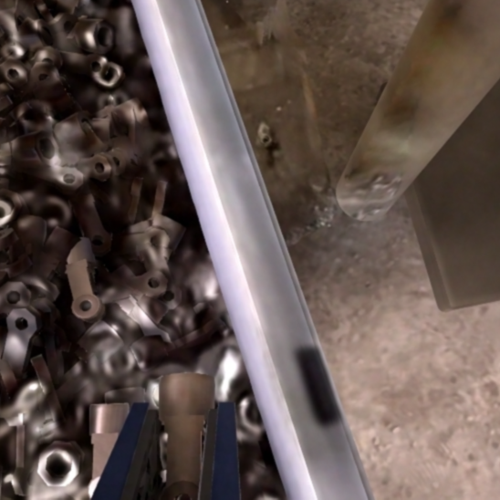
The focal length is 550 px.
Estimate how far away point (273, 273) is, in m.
0.152
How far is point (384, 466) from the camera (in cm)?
75.2
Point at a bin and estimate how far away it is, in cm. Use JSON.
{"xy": [171, 12], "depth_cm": 17.5}
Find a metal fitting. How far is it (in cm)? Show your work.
Position in the image: (79, 265)
Edge pixels: (74, 246), (92, 322)
Size in the image = sqrt((92 - 74)^2 + (322 - 246)^2) = 78 px
True size: about 3.1 cm
Depth = focal length * true size / size in the image = 550 * 3.1 / 78 = 21.9 cm
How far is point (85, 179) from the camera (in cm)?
23.9
